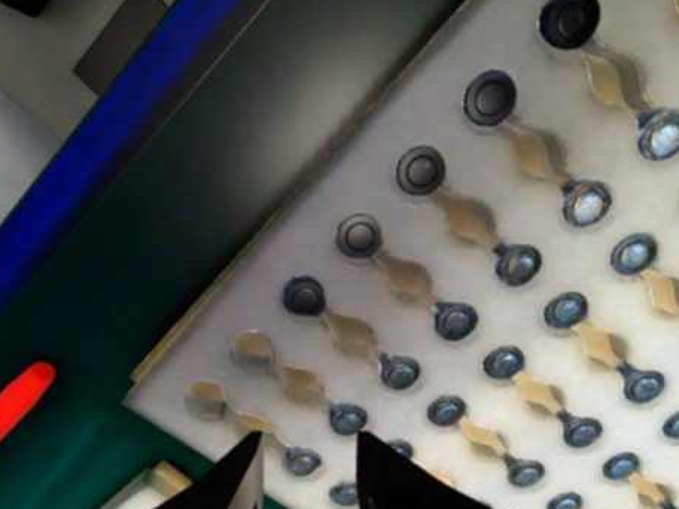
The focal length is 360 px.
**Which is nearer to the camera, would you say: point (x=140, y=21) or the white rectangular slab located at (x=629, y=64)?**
The white rectangular slab located at (x=629, y=64) sits closer.

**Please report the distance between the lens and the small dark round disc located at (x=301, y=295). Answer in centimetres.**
Somewhere near 9.8 centimeters.

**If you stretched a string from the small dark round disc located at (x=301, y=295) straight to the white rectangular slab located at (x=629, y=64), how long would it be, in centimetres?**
Close to 9.7 centimeters.

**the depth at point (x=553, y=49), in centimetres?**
Depth: 8.8 centimeters.

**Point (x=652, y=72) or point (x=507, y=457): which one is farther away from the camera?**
Point (x=507, y=457) is more distant.

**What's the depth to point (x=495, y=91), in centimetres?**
Around 8.8 centimeters.

